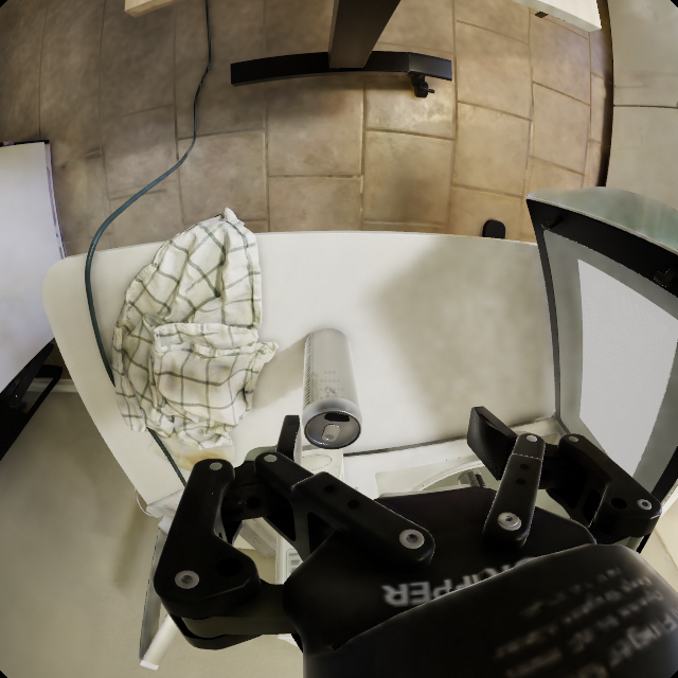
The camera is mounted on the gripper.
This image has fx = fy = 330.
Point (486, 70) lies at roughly 78 centimeters from the camera.
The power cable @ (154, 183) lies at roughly 43 centimeters from the camera.
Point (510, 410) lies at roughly 52 centimeters from the camera.
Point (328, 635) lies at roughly 4 centimeters from the camera.
